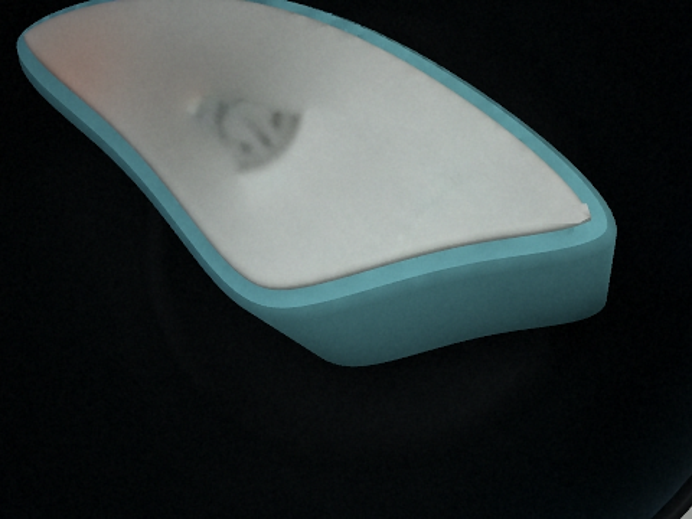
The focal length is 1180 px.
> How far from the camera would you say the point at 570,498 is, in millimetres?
217
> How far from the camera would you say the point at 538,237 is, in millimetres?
178
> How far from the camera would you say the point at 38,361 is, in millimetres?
243
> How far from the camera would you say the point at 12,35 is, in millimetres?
243
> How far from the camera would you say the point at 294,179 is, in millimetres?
184
